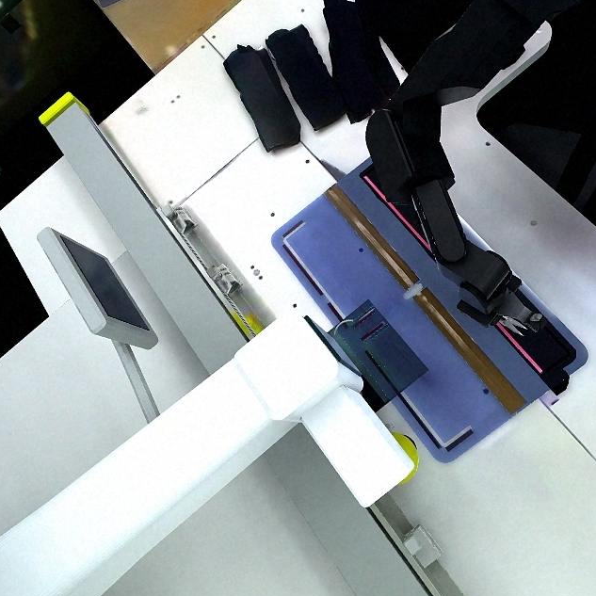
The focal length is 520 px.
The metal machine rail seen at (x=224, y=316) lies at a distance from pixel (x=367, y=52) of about 0.7 metres.
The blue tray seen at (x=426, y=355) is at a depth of 1.1 metres.
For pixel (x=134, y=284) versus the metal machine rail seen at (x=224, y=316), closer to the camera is the metal machine rail seen at (x=224, y=316).
